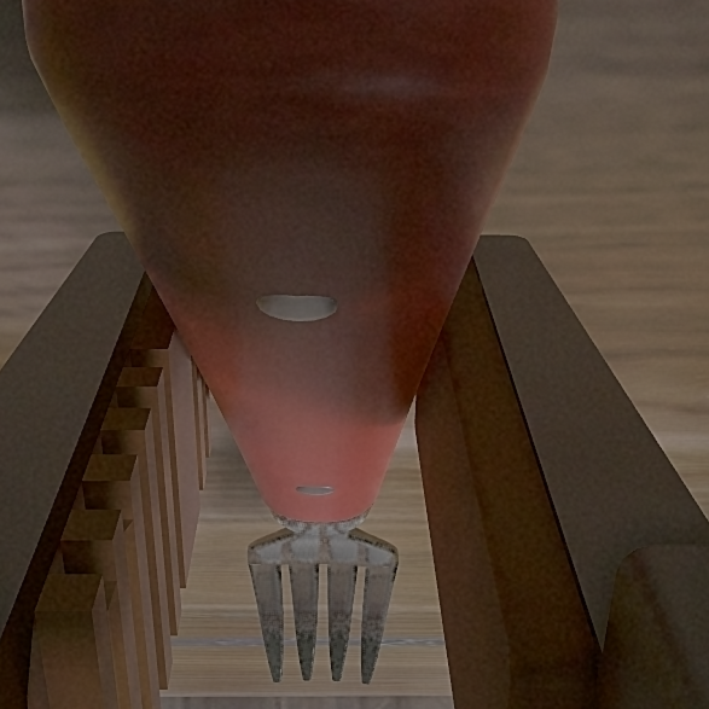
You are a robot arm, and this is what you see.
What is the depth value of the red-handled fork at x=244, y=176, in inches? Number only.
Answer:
1.2
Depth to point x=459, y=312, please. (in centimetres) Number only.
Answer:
6.1
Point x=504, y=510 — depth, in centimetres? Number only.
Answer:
4.4
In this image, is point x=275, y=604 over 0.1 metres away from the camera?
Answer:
Yes
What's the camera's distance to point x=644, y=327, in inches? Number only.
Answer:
5.2
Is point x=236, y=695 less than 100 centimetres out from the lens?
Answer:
Yes
